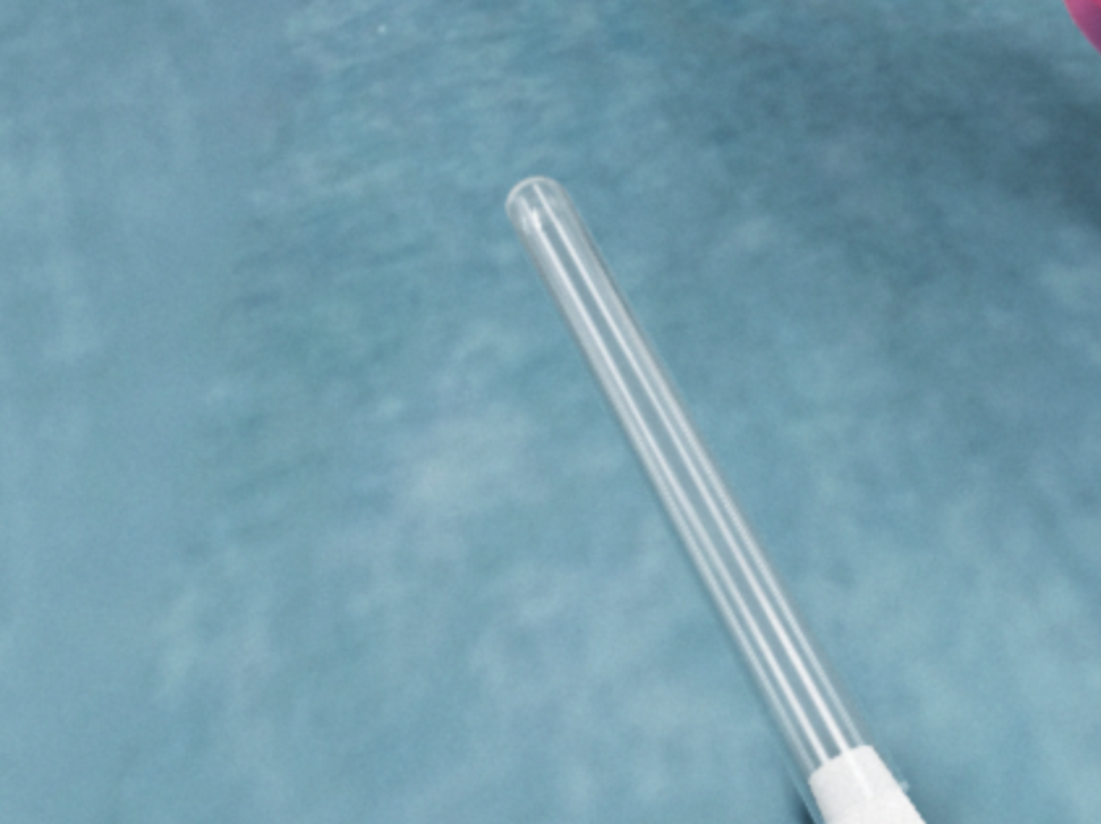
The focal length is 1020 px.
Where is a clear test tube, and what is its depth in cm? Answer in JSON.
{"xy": [780, 639], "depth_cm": 21.6}
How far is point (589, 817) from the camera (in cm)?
21.7
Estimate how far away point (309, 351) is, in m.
0.29
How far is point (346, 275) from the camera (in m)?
0.30
